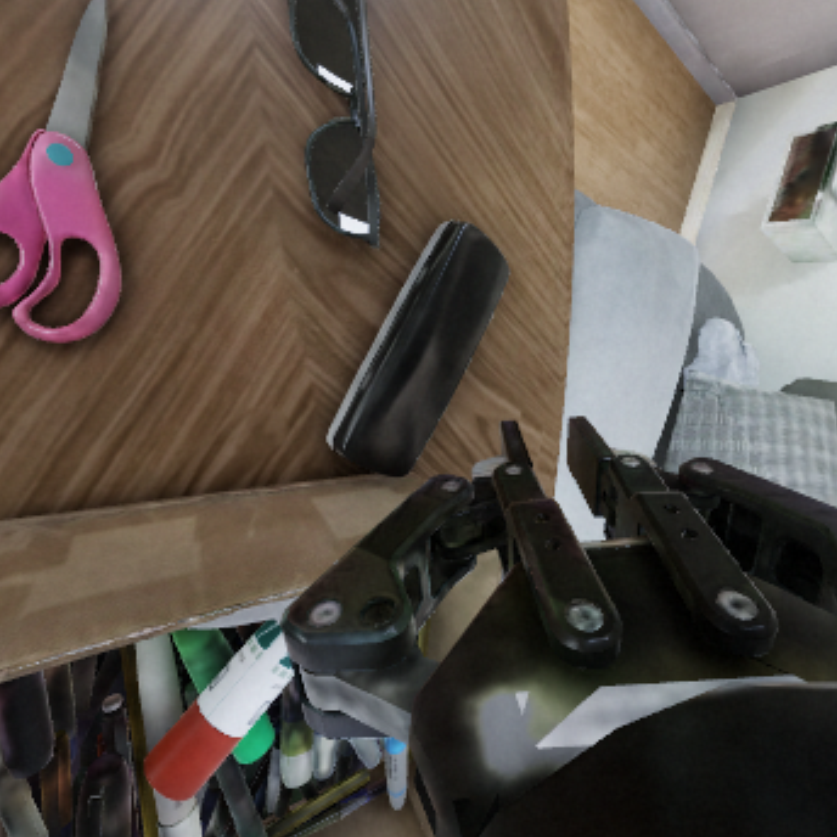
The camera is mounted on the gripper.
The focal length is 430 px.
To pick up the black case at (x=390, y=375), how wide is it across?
Around 2.2 inches
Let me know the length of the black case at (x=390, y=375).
Around 6.1 inches
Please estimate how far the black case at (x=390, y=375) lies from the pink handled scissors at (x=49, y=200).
Around 6.0 inches
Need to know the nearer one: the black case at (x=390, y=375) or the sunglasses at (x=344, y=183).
The sunglasses
